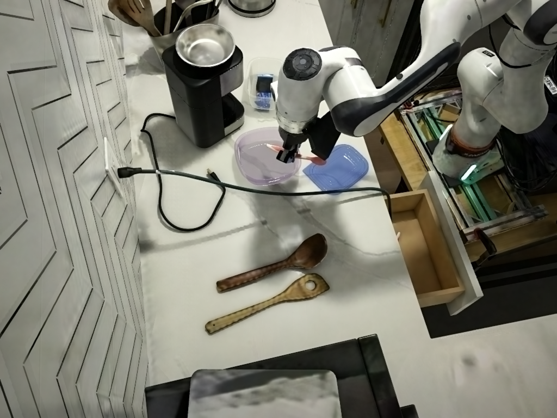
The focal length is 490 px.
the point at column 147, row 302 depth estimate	1123 mm
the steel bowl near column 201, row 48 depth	1146 mm
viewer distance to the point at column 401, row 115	1605 mm
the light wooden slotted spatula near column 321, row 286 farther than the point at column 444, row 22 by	304 mm
